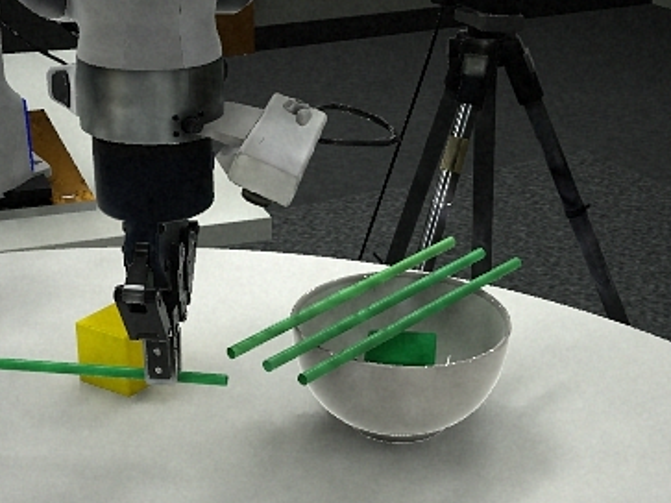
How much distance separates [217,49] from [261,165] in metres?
0.084

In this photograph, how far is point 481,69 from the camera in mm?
1411

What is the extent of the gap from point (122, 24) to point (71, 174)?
63.9cm

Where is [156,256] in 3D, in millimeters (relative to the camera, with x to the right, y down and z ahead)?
(-111, 3, 813)

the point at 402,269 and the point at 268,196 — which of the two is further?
the point at 402,269

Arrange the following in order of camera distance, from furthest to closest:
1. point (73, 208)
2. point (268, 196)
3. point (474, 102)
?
1. point (474, 102)
2. point (73, 208)
3. point (268, 196)

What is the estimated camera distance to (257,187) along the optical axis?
76.9cm

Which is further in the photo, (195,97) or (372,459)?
(372,459)

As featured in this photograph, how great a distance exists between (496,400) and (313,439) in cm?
14.7

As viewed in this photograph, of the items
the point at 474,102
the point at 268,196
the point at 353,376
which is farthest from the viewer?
the point at 474,102

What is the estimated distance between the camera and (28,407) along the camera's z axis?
946 mm

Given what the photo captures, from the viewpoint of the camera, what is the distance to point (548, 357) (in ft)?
3.362

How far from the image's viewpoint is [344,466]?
0.875 metres

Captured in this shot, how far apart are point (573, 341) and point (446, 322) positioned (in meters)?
0.141

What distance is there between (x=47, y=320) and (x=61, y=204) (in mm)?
247

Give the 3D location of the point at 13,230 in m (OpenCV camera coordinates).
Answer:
(-0.308, -0.020, 1.263)

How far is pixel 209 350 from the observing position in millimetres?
1031

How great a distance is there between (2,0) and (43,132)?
0.414 meters

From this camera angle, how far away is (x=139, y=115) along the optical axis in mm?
776

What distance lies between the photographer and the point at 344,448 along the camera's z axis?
89.7cm

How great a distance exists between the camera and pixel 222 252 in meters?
1.215

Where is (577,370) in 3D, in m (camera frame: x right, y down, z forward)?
(0.189, 0.093, 1.005)

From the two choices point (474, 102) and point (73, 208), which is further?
point (474, 102)
